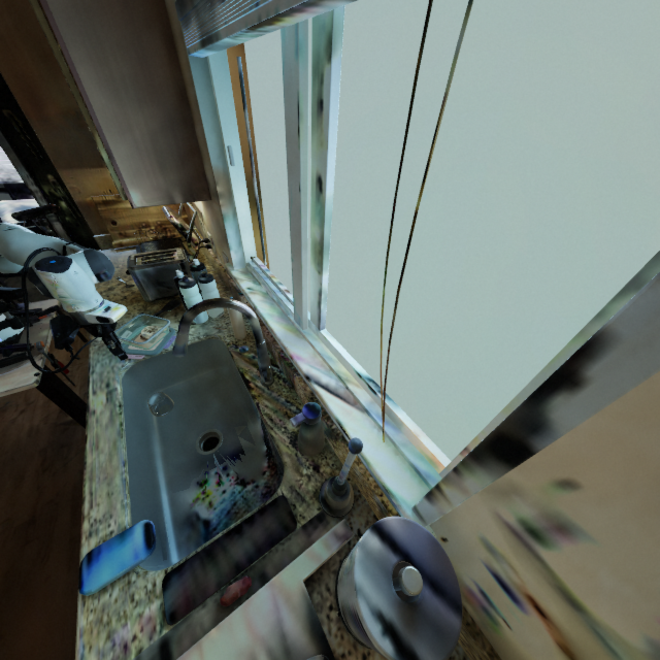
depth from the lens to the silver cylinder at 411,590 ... 0.32 m
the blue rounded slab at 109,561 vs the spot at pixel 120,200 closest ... The blue rounded slab at 109,561
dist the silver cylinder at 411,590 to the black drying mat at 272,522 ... 0.42 m
